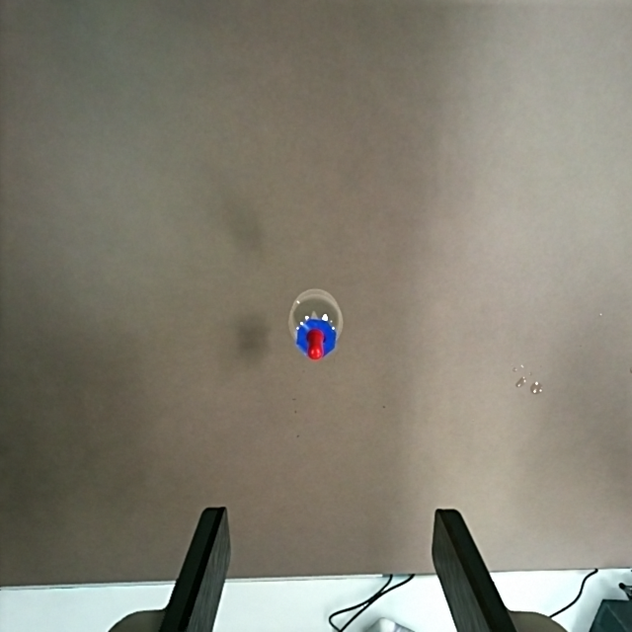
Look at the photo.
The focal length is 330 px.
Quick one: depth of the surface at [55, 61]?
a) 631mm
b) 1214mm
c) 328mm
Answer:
c
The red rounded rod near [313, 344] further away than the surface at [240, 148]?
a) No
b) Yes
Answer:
a
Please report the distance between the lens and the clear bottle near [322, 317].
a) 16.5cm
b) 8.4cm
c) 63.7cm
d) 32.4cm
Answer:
d
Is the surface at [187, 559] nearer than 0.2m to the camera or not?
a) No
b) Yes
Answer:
b
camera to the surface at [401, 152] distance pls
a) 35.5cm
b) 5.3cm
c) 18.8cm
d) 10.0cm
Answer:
a
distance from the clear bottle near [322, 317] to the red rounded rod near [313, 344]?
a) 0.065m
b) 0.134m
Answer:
a
